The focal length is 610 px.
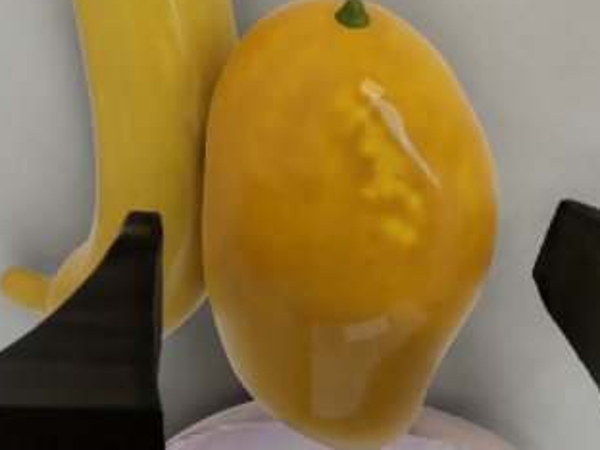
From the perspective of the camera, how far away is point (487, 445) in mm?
179

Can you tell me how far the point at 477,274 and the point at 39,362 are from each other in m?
0.088

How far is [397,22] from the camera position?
0.362ft

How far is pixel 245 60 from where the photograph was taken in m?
0.109

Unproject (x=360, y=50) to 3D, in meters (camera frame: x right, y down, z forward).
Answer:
(0.011, -0.029, 0.102)

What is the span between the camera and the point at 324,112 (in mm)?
102

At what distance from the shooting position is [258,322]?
123 mm

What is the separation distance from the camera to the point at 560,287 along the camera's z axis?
0.131 metres

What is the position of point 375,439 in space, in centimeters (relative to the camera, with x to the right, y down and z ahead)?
(2.1, 5.4, 14.8)

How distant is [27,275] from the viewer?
0.651ft

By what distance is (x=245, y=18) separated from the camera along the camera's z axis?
0.499 feet

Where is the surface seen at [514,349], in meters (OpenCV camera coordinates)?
(0.068, 0.039, 0.182)

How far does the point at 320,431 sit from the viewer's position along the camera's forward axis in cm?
14.3
